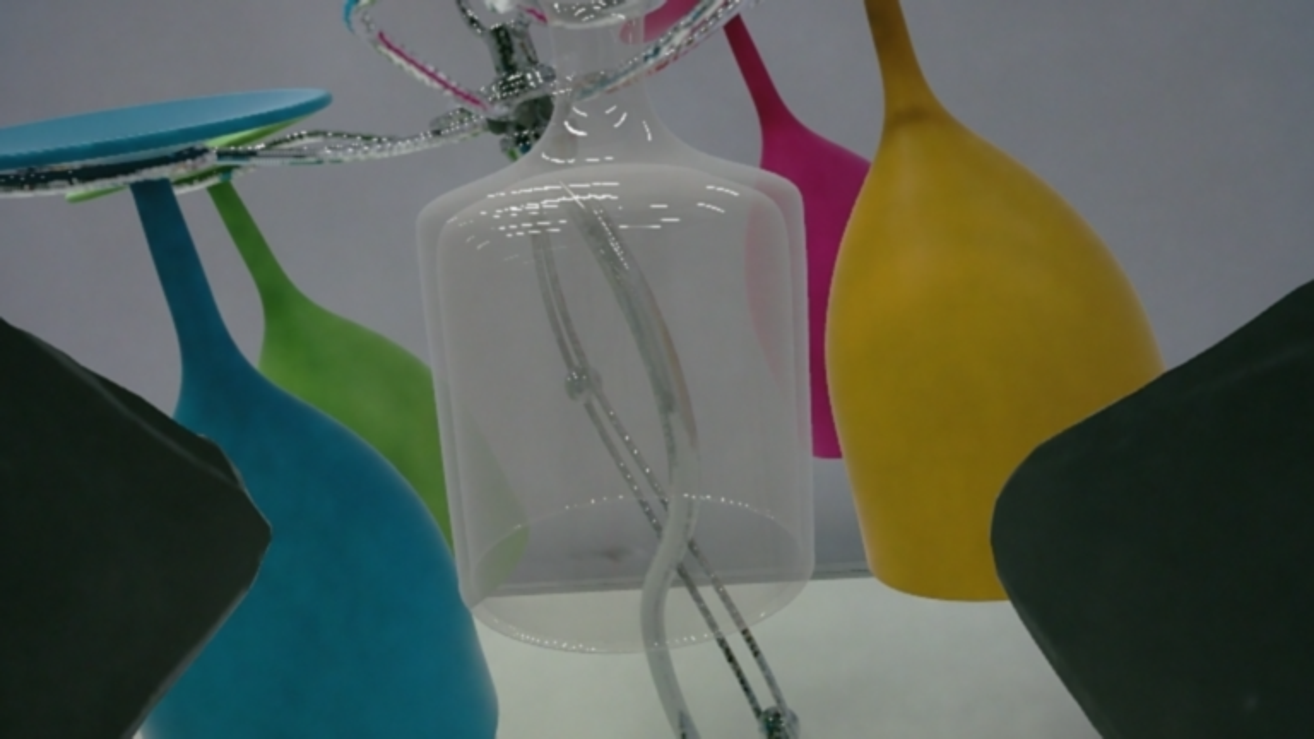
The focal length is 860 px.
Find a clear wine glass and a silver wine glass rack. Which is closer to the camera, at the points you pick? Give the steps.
Clear wine glass: at (656, 254), depth ≈ 12.2 cm
Silver wine glass rack: at (509, 105), depth ≈ 21.3 cm
Compare the depths: 12.2 < 21.3
Closer: clear wine glass
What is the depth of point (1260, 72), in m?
0.414
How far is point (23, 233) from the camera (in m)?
0.699
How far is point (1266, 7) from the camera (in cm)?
40.4
